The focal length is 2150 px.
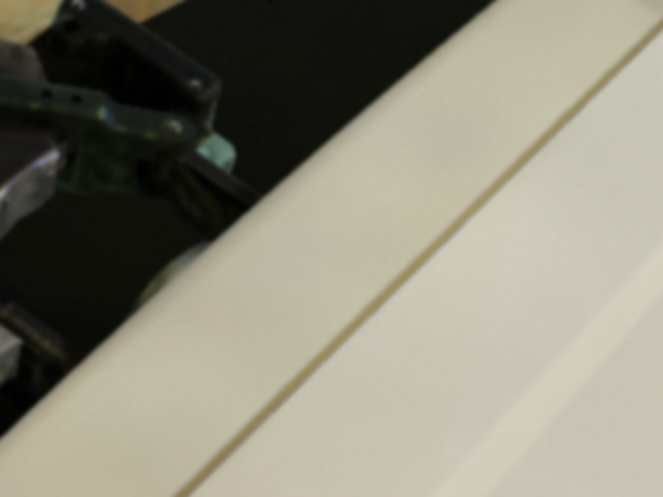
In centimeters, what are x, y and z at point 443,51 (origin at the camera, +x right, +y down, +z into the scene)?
(3.0, -5.3, 57.6)

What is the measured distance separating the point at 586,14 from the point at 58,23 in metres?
0.164

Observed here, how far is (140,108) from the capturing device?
63.3 cm

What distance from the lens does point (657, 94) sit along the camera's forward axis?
0.567m

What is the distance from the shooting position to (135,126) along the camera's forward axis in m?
0.627

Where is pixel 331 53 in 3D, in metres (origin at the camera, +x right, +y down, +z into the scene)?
(0.000, -0.202, 2.219)

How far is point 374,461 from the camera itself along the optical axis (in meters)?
0.467

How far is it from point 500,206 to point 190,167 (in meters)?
0.127

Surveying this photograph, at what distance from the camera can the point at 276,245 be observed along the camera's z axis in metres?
0.515

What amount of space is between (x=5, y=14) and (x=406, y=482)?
0.542 metres

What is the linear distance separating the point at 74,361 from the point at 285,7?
1724 millimetres

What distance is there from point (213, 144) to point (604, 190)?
14.4 centimetres

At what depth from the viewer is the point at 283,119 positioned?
213.6 cm

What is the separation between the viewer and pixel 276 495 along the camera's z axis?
1.503 ft

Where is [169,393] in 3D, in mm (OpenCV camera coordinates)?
(-36, 32, 478)

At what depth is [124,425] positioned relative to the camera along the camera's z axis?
1.542ft

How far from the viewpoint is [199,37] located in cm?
222.4
